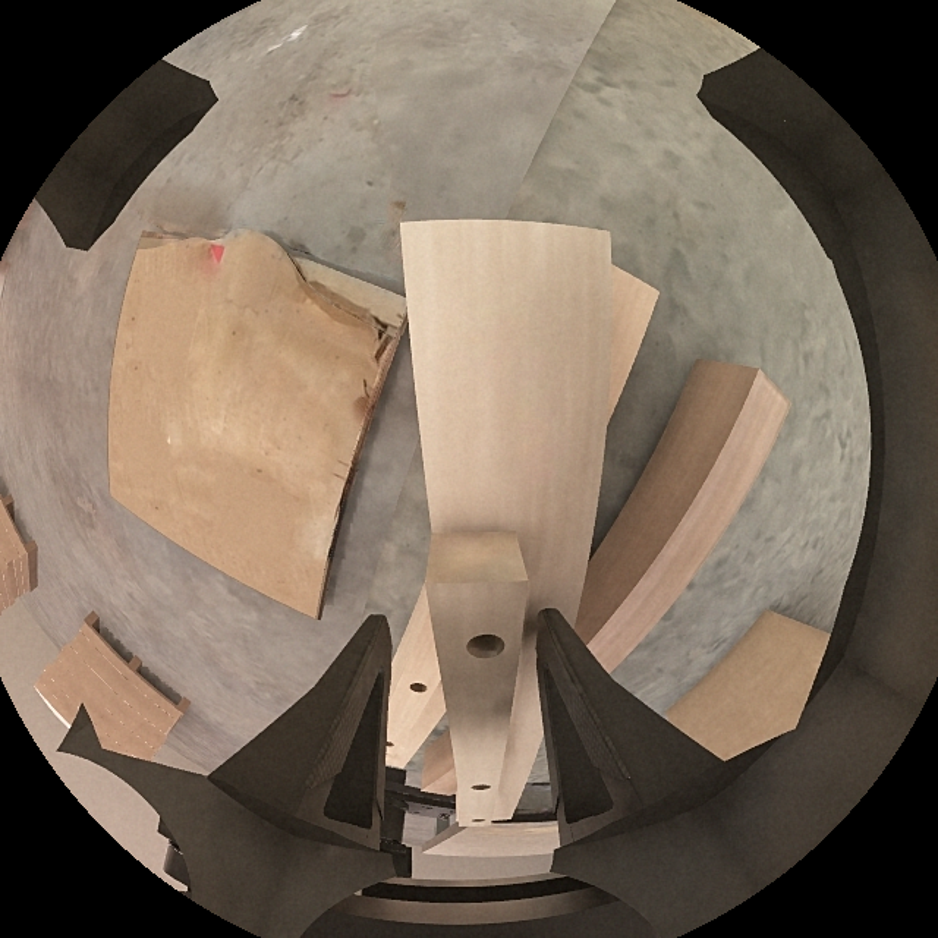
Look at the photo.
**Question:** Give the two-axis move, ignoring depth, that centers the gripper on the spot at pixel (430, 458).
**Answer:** 7 mm left and 50 mm up should do it.

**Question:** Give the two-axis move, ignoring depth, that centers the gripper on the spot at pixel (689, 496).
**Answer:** 92 mm right and 18 mm up should do it.

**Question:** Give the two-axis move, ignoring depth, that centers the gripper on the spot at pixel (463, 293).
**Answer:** 1 mm right and 86 mm up should do it.

